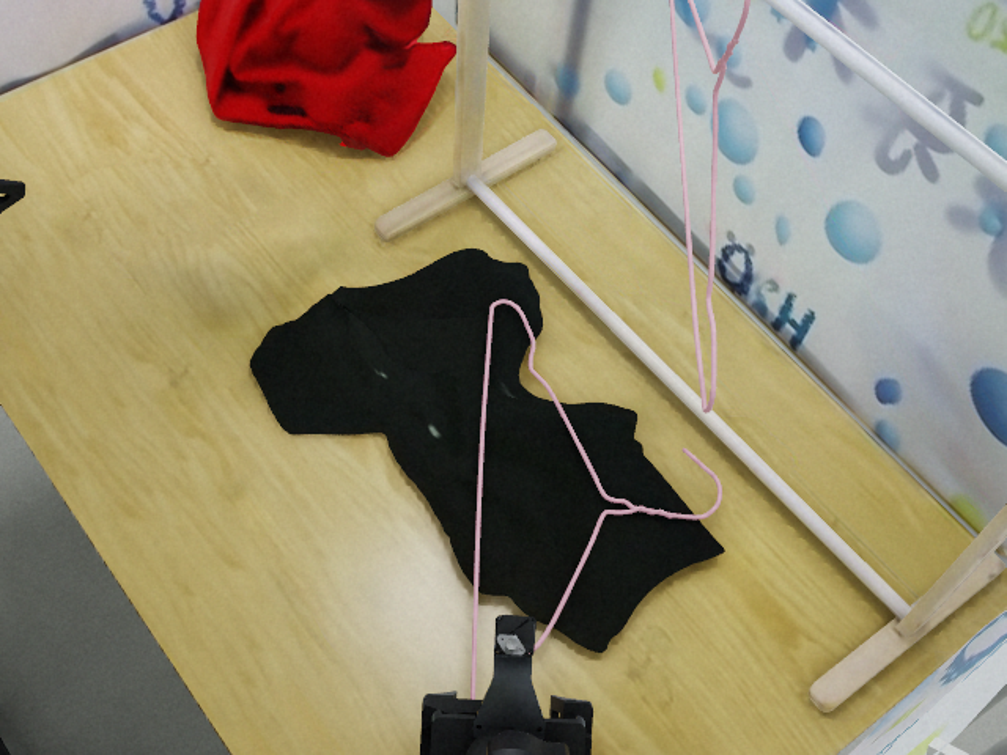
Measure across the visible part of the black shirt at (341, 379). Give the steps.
Physical size ~ 21.4 cm
Opposite edges: (251, 355), (481, 418)
Size in the image = sqrt((481 - 251)**2 + (418 - 355)**2) = 238 px
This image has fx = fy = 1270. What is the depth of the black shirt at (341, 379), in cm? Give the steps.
Distance from the camera = focal length * physical size / size in the image = 1270 * 21.4 / 238 = 114.2 cm
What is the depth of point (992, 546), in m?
0.87
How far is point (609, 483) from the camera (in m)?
1.07
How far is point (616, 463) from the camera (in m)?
1.08
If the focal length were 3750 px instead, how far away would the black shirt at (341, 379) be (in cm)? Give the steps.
Distance from the camera = focal length * physical size / size in the image = 3750 * 21.4 / 238 = 337.2 cm
